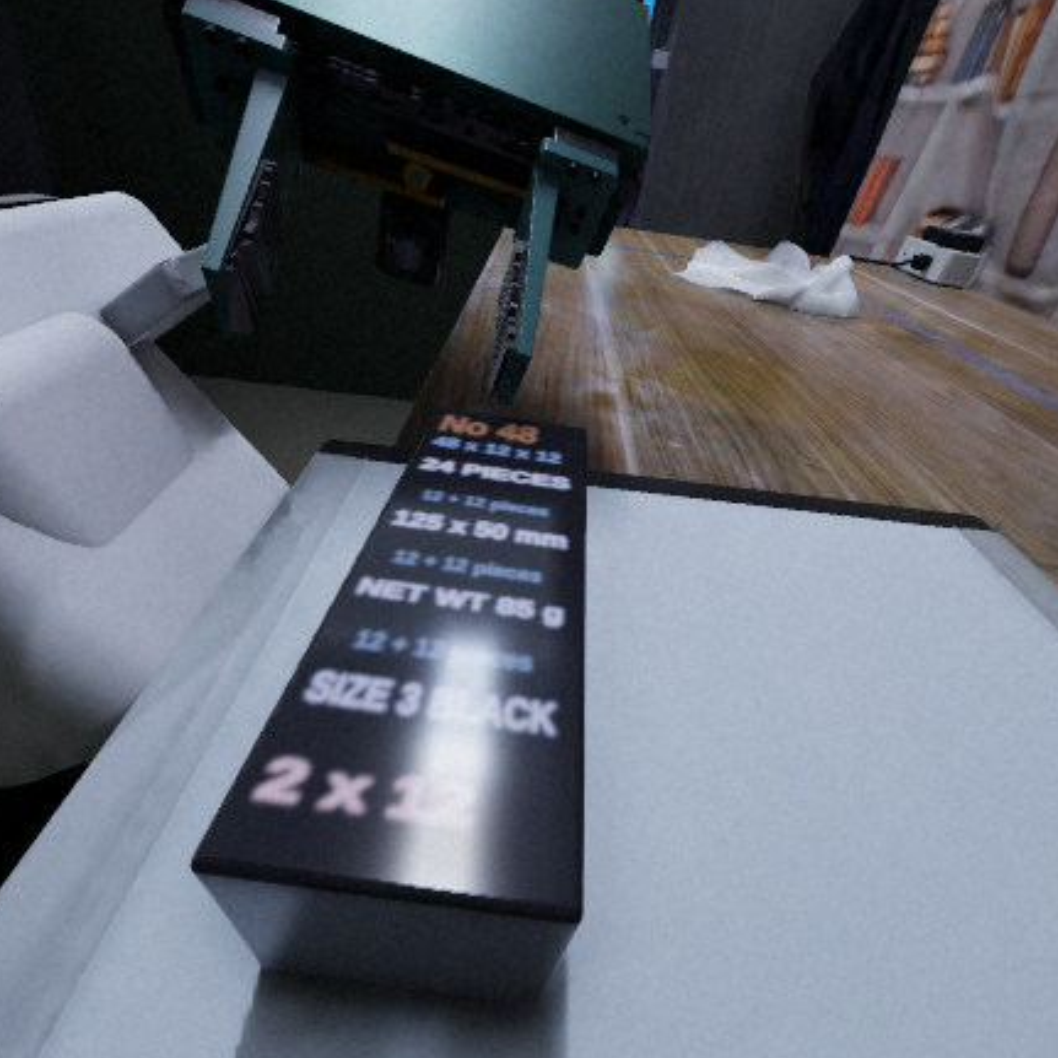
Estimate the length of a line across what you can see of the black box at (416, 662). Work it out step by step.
Physical span: about 12.7 cm
Opposite edges: (374, 981), (451, 408)
Span in pixels = sqrt((451 - 374)^2 + (981 - 408)^2) = 578 px
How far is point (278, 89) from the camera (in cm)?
15.3
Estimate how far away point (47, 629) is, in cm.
32.3
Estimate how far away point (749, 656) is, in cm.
15.0
